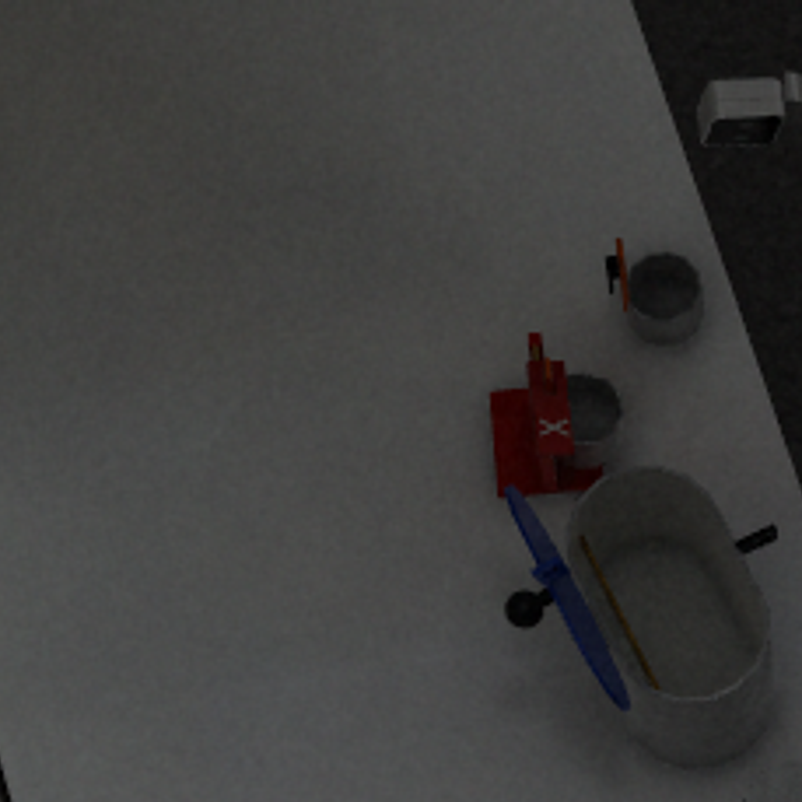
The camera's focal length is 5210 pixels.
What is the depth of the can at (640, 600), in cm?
313.7
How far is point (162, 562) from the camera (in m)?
3.128
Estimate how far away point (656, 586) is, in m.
3.086
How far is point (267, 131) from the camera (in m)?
3.218
